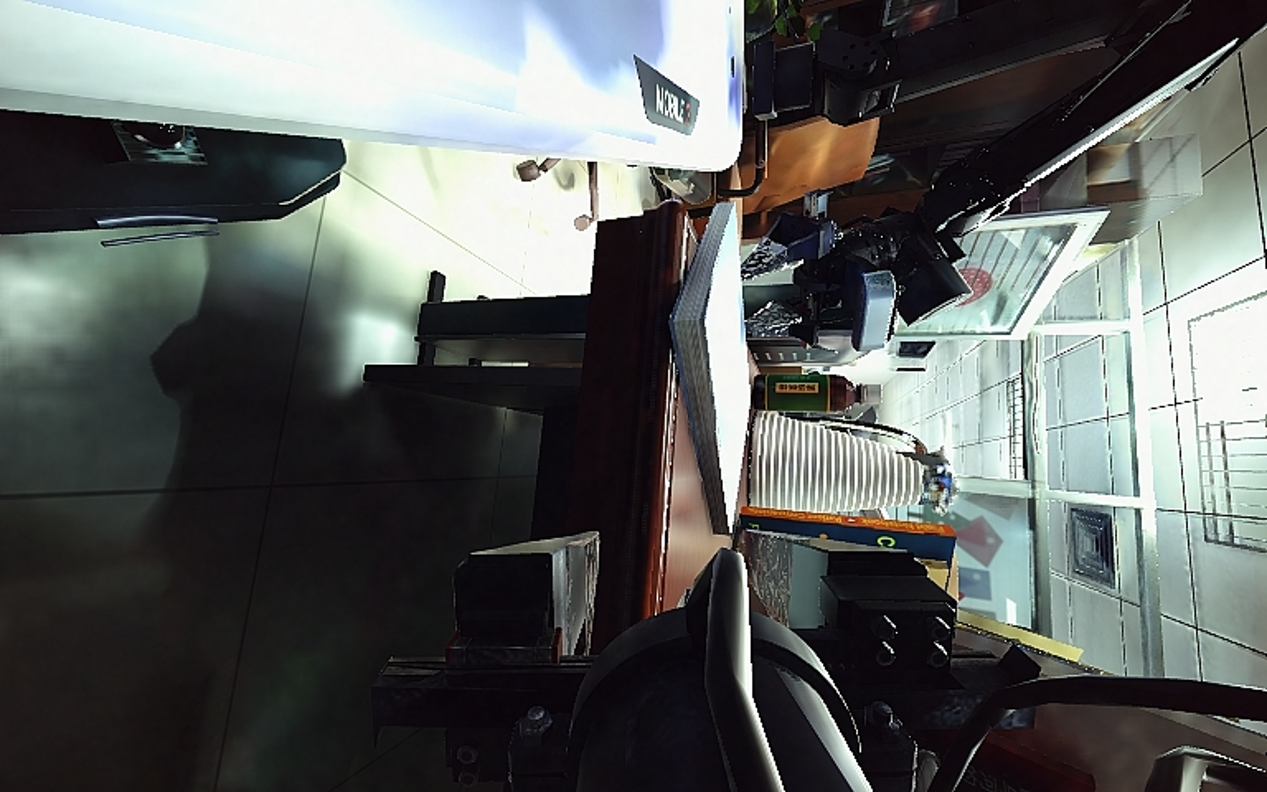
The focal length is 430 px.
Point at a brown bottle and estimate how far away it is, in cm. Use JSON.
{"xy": [833, 391], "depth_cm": 60.5}
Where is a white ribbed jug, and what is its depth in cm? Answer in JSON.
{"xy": [837, 464], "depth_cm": 58.9}
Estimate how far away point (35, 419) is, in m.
0.51
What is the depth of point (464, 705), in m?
0.11
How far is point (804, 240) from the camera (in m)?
0.39
